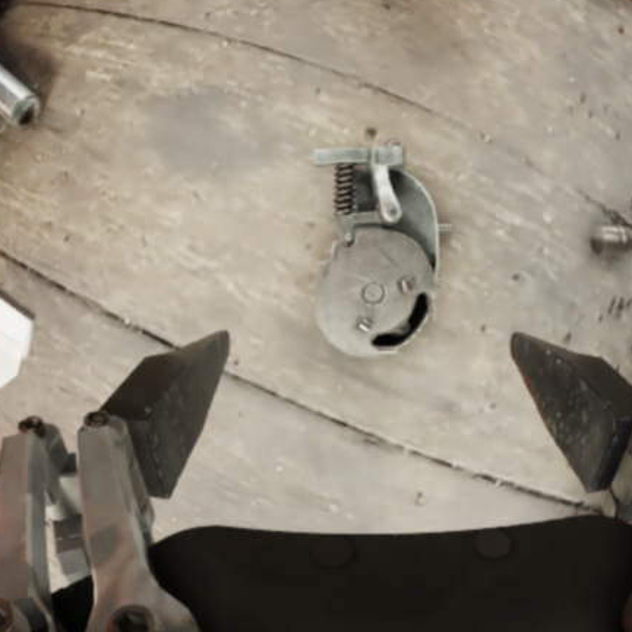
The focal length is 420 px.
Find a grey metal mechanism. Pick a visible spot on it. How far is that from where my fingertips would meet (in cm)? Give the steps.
Where the fingertips would meet: at (372, 331), depth ≈ 13.5 cm
Grey metal mechanism: at (365, 305), depth ≈ 18.8 cm
Ahead = object depth − fingertip depth = 18.8 − 13.5 = 5.3 cm
Right of the fingertips ≈ 0.2 cm
Down from the fingertips ≈ -0.8 cm
Total distance = √(ahead² + right² + down²) = √(5.3² + 0.2² + (-0.8)²) = 5.4 cm
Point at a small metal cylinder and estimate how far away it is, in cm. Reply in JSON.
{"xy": [613, 239], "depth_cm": 20.2}
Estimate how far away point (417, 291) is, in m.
0.19
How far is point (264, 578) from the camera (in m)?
0.04
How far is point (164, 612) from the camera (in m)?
0.03
